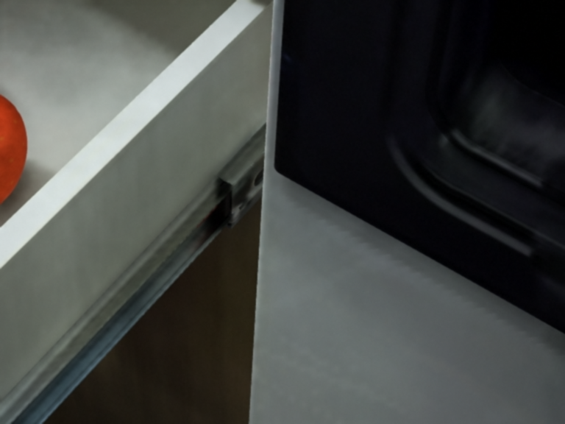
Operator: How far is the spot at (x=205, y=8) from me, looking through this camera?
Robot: about 81.1 centimetres
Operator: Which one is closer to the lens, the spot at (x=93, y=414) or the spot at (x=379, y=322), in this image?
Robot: the spot at (x=379, y=322)
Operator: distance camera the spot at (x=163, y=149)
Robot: about 66.4 centimetres
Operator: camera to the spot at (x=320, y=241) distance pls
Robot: about 46.4 centimetres
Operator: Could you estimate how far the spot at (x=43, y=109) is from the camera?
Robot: about 76.5 centimetres
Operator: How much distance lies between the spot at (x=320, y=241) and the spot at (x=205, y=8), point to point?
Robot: about 36.9 centimetres
